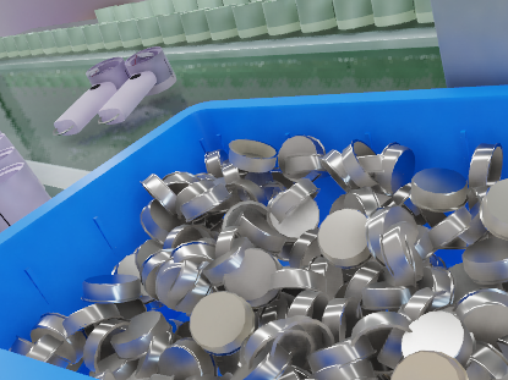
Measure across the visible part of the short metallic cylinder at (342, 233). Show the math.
Actual size: about 2.5 cm
Edges: (340, 208), (346, 269)
Size in pixels = sqrt((346 - 340)^2 + (269 - 208)^2) = 61 px
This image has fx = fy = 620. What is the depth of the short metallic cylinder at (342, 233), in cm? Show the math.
Depth = focal length * actual size / size in pixels = 620 * 2.5 / 61 = 25.4 cm
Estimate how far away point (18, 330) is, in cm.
27.5
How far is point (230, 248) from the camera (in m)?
0.263
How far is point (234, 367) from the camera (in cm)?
26.2
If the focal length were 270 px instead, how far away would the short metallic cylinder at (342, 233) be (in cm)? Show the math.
Depth = focal length * actual size / size in pixels = 270 * 2.5 / 61 = 11.1 cm
